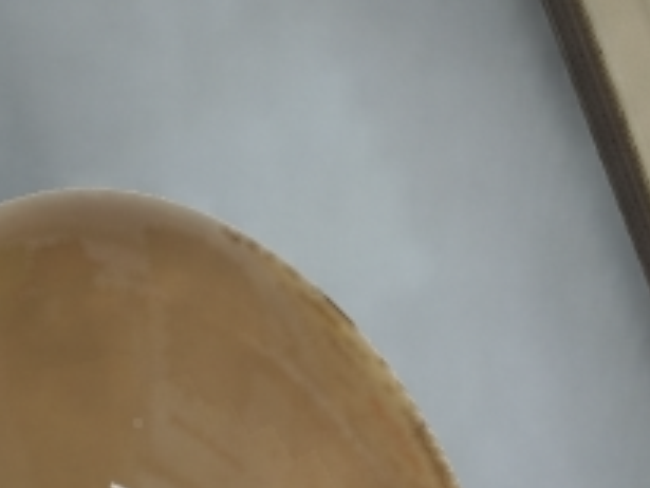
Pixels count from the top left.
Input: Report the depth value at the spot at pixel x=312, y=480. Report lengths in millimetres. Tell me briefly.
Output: I'd say 82 millimeters.
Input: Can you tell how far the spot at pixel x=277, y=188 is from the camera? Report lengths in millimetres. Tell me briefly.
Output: Estimated at 242 millimeters.
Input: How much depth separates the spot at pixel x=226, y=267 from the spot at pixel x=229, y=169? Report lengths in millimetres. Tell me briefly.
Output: Approximately 154 millimeters.
